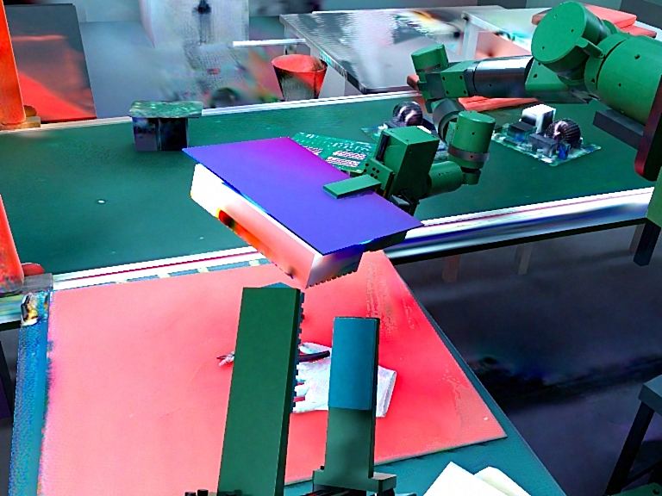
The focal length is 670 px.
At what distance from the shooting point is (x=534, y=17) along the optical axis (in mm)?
2230

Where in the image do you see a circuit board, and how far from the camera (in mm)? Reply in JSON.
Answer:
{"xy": [534, 136], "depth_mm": 1530}

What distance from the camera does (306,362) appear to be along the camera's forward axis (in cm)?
88.5

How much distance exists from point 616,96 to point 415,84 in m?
1.006

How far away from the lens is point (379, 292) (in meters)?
1.039

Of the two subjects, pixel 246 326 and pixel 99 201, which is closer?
pixel 246 326

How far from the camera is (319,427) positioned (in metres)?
0.799

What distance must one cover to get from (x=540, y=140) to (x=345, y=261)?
0.968 m

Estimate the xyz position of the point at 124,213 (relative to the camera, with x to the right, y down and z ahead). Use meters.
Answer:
(-0.371, -0.061, 1.211)

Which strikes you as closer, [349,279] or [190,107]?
[349,279]

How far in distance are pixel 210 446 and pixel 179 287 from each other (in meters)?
0.320

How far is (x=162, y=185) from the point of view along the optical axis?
1312 mm

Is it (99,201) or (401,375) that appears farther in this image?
(99,201)

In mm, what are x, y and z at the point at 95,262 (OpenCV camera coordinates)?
(-376, 23, 1077)

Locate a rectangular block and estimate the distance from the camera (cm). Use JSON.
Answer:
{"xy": [288, 206], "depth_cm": 72.4}

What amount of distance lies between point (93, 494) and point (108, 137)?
0.968m

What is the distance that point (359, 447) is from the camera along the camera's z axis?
33.5 cm

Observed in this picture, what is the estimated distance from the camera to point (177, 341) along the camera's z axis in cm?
91.8

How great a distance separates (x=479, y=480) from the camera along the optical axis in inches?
29.06
